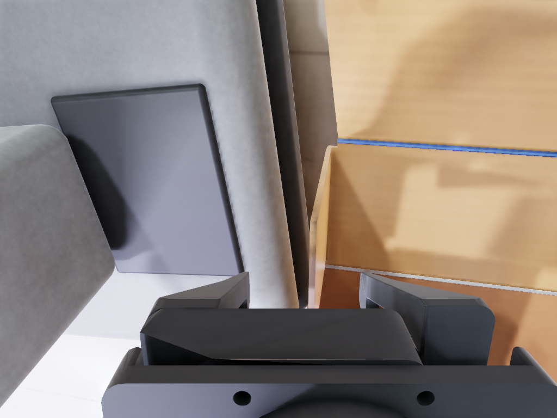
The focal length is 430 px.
The real-world distance between the surface at (334,406) and the surface at (388,371) is approximately 0.6 inches.
Of the surface at (370,219) and the surface at (87,195), the one farther from the camera is the surface at (87,195).
In this photo, of the surface at (334,406) and the surface at (401,111), the one closer to the camera is the surface at (334,406).
